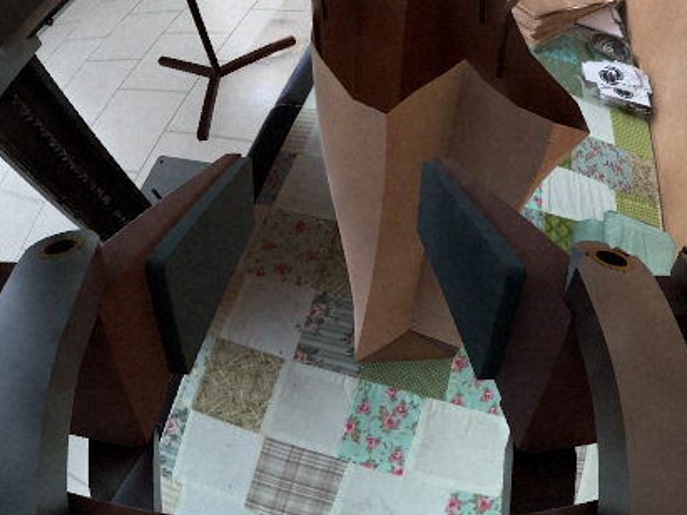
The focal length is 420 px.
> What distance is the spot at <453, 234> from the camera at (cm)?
7.5 centimeters
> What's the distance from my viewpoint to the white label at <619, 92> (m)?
0.537 meters
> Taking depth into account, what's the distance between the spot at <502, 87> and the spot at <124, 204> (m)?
0.822 meters
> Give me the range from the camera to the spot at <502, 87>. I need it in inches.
8.2 inches
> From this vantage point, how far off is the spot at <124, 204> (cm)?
81.1 centimeters
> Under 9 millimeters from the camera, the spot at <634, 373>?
no
